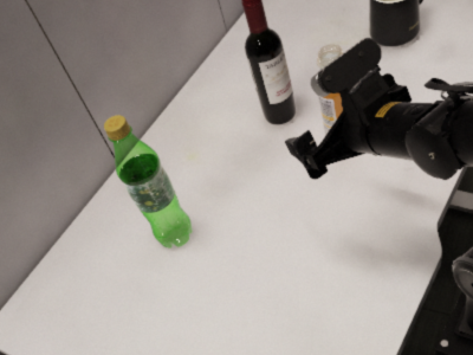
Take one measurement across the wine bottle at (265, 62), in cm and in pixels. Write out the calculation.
True span ≈ 6.1 cm
Endpoints: (249, 67), (285, 58)
Span in pixels = √((285 - 249)² + (67 - 58)²) = 37 px
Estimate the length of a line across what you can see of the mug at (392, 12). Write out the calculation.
True span ≈ 9.0 cm
Endpoints: (369, 12), (419, 12)
Span in pixels = 419 - 369 = 50 px
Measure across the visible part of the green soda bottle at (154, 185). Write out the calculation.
True span ≈ 6.2 cm
Endpoints: (131, 198), (170, 178)
Span in pixels = √((170 - 131)² + (198 - 178)²) = 44 px
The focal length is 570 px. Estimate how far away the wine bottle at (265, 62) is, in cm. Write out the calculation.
Distance from the camera = focal length × true span / span in pixels = 570 × 6.1 / 37 = 94.0 cm
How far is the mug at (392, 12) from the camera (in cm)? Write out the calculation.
Distance from the camera = focal length × true span / span in pixels = 570 × 9.0 / 50 = 102.6 cm
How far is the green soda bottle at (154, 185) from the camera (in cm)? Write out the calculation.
Distance from the camera = focal length × true span / span in pixels = 570 × 6.2 / 44 = 80.3 cm
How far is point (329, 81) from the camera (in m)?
0.583
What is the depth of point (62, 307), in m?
0.908
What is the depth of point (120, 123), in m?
0.740
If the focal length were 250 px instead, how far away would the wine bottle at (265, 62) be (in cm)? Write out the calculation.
Distance from the camera = focal length × true span / span in pixels = 250 × 6.1 / 37 = 41.2 cm
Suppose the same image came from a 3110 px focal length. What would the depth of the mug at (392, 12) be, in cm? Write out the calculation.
Distance from the camera = focal length × true span / span in pixels = 3110 × 9.0 / 50 = 559.8 cm
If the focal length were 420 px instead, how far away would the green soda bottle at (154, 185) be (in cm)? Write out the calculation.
Distance from the camera = focal length × true span / span in pixels = 420 × 6.2 / 44 = 59.2 cm
